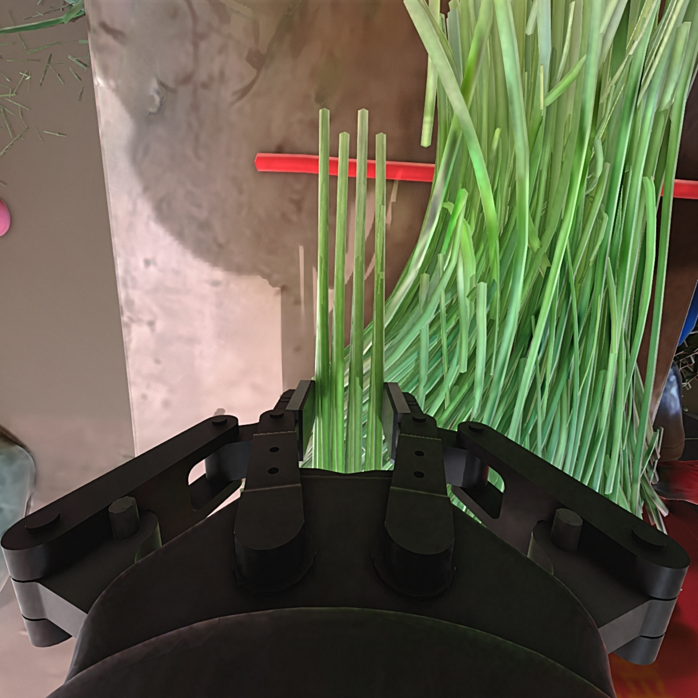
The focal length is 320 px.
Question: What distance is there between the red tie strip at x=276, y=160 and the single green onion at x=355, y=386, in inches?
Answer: approx. 6.6 inches

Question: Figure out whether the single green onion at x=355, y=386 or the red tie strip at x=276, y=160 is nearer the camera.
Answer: the single green onion

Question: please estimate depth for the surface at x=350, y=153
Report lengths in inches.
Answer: approx. 8.5 inches

